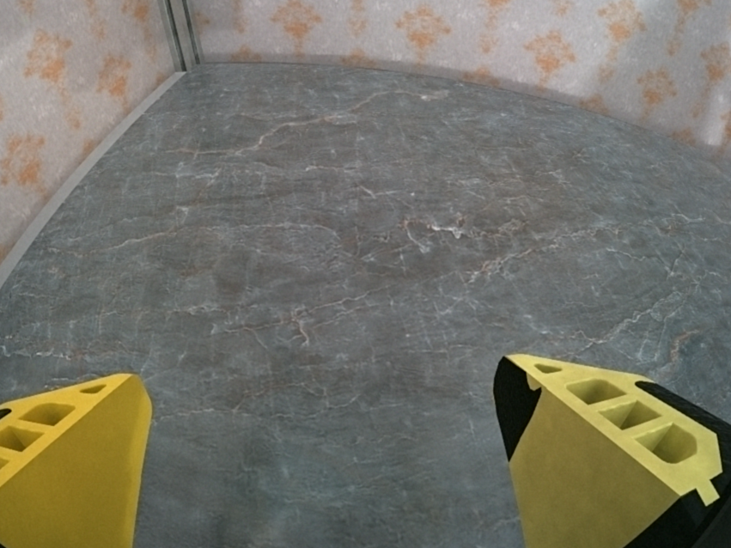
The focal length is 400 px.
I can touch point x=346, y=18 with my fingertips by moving 3.4 cm right, 12.4 cm up and 39.2 cm forward.
